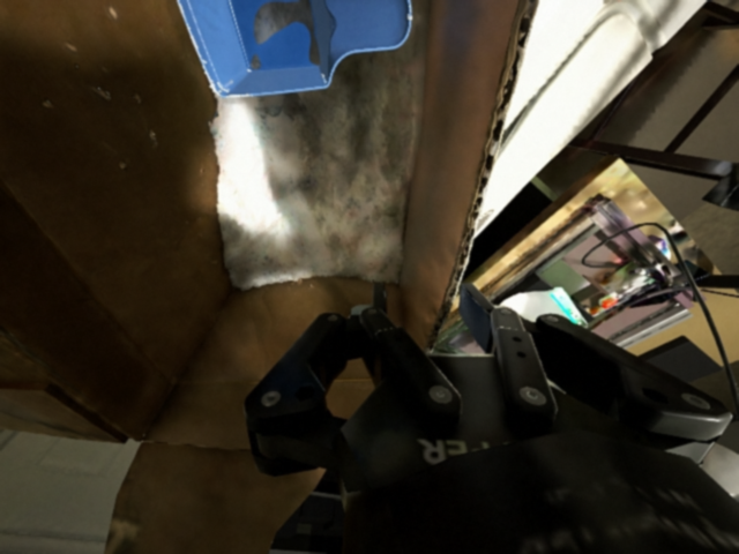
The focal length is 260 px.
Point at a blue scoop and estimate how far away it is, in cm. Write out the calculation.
Pixel: (218, 38)
Endpoints: (195, 49), (393, 49)
Size in the image = 393 - 195 = 198 px
Actual size ≈ 12.0 cm
Depth = focal length * actual size / size in the image = 260 * 12.0 / 198 = 15.8 cm
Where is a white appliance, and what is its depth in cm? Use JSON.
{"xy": [594, 65], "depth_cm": 28.2}
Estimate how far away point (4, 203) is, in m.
0.085
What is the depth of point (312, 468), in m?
0.082
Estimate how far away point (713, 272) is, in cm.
57.8
